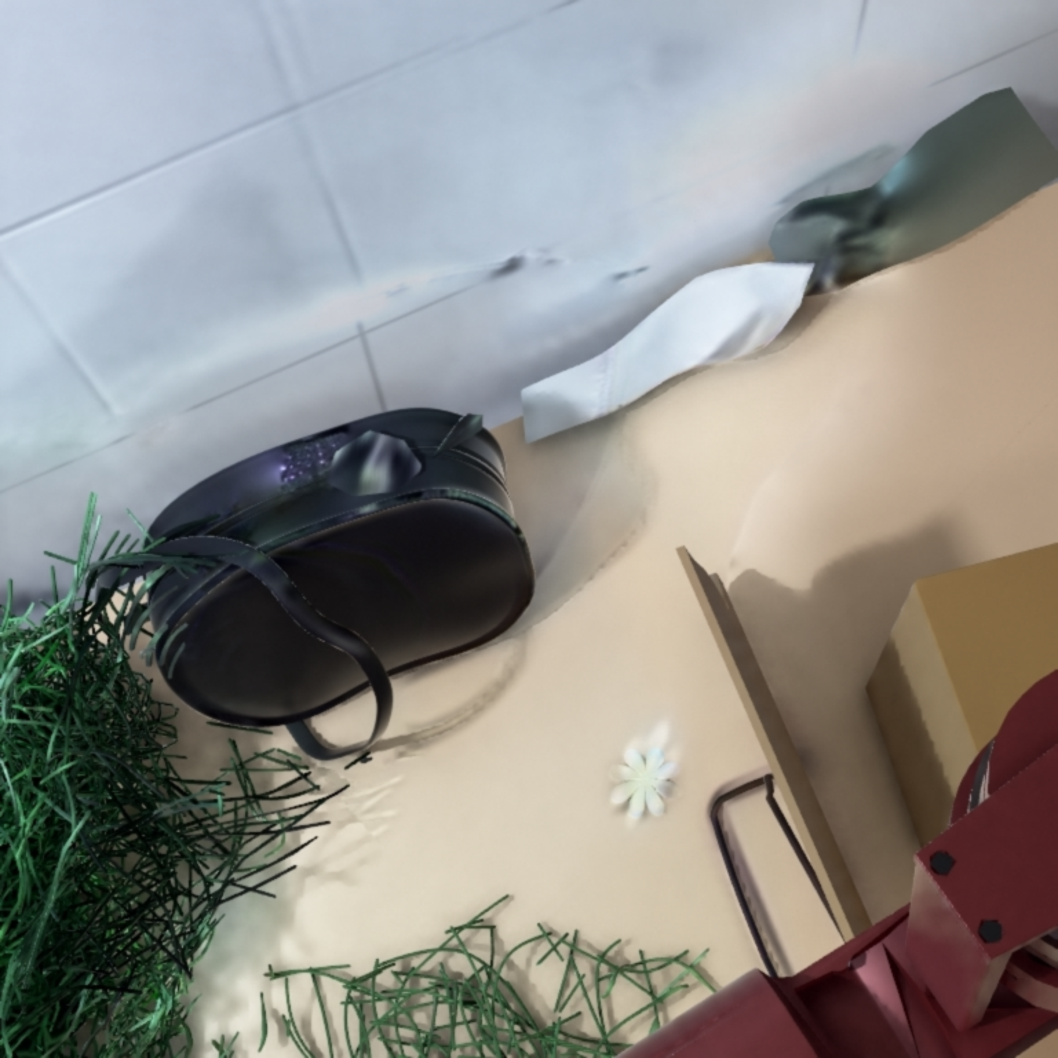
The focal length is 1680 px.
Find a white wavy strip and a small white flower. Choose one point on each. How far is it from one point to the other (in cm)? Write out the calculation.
White wavy strip: pixel (759, 302), depth: about 99.0 cm
Small white flower: pixel (634, 785), depth: about 92.5 cm
Gap in the image plane: about 28.6 cm
Depth gap = 99.0 - 92.5 = 6.5 cm
Total distance = sqrt(gap in the image plane^2 + depth gap^2) = sqrt(28.6^2 + 6.5^2) = 29.3 cm
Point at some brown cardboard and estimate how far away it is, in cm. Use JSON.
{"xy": [831, 865], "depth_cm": 76.3}
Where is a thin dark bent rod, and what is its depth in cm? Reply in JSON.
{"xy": [726, 796], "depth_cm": 92.0}
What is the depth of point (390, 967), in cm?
89.9
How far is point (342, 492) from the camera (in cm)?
83.4
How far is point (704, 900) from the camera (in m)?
0.905
